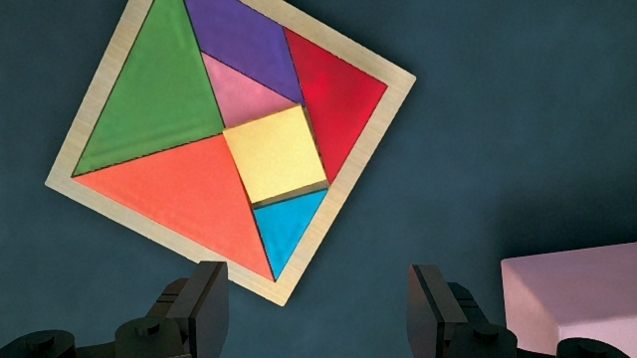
If I'm looking through this camera, how far away is the point at x=153, y=201? Tell me briefly.
Estimated at 252 millimetres.

In the actual world, the point at x=388, y=116 is how far from the point at x=281, y=53? Tell me briefly.
Approximately 53 millimetres.

Estimate the real-world distance between the point at x=209, y=298 and the point at x=312, y=49. Tell me briefly.
Best guess: 134 millimetres.

Estimate the true distance between the point at x=365, y=26 and the point at x=153, y=201. Answer in a sentence.
My estimate is 120 millimetres.

Estimate depth: the point at x=281, y=53. Tell me briefly.
Depth: 237 millimetres.

nearer the camera? the point at x=155, y=334 or the point at x=209, y=298
Tell me briefly.
Should be the point at x=155, y=334.

Has the point at x=388, y=116 got more than 100 millimetres of space between it and the camera?
Yep

